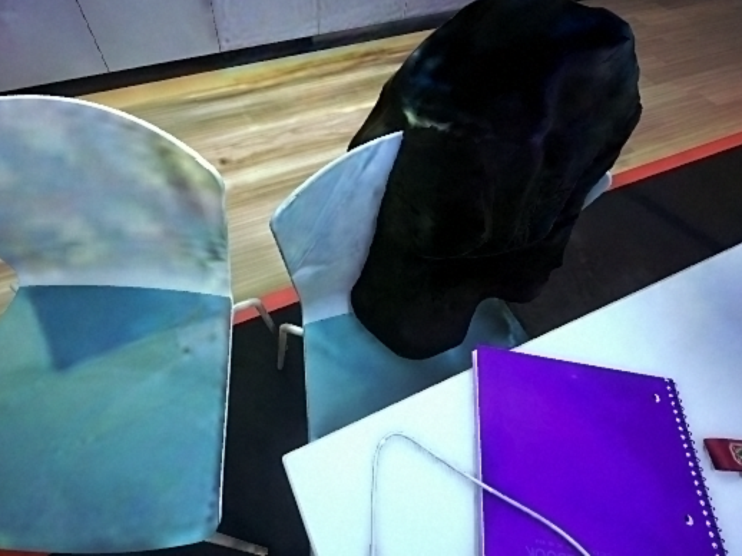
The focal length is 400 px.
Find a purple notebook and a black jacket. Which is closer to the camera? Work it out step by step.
Purple notebook: pixel (606, 486), depth ≈ 35.6 cm
Black jacket: pixel (535, 63), depth ≈ 40.5 cm
Comparison: 35.6 < 40.5
Closer: purple notebook
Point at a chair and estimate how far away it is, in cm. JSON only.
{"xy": [99, 432], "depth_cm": 60.5}
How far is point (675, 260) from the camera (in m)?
1.438
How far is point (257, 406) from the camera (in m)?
1.098
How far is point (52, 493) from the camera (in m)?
0.558
